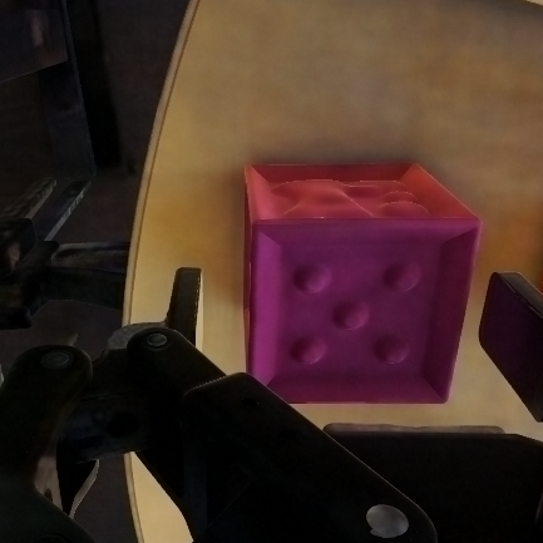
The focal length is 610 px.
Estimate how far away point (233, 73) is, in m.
0.18
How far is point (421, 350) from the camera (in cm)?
16.3
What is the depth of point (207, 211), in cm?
20.1
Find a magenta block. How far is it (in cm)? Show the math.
Location: (366, 326)
Endpoints: (243, 283), (471, 283)
Size in the image = 471 − 243 = 228 px
Physical size ≈ 5.6 cm
Distance = focal length × physical size / size in the image = 610 × 5.6 / 228 = 15.0 cm
